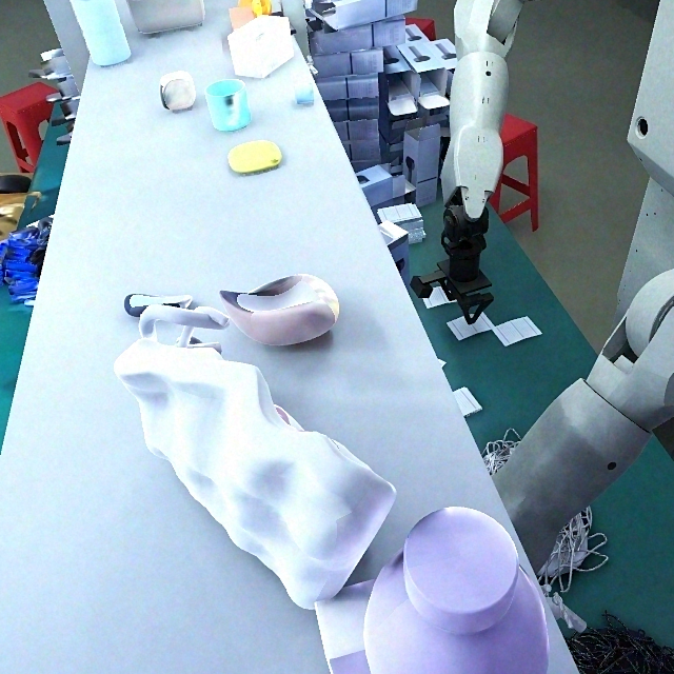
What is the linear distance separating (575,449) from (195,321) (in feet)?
1.437

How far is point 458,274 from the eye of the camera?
3.877 ft

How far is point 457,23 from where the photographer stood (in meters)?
1.201

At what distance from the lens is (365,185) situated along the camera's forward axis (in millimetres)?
1508

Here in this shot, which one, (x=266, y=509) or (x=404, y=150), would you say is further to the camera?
(x=404, y=150)

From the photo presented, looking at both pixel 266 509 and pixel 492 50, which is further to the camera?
pixel 492 50

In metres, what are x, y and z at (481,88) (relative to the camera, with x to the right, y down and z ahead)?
(0.260, -0.445, 1.132)

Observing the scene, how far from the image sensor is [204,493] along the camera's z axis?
1.400 feet

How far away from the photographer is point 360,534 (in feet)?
0.821

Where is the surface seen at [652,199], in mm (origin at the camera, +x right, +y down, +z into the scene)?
(521, -227, 1043)

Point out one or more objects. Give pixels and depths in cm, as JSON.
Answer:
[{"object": "white bag", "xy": [300, 480], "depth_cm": 24.2}, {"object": "standing grey box", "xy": [424, 174], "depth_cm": 157.9}, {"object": "large pale bottle", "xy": [104, 38], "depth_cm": 120.3}]

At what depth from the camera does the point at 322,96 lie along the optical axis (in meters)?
1.496

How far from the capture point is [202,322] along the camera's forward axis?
455mm

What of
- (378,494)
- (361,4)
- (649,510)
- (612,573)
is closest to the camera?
(378,494)

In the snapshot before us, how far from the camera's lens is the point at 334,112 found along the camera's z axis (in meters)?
1.527

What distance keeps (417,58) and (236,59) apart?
60.3 cm

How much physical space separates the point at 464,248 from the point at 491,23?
423 mm

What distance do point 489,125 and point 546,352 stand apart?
44.6 centimetres
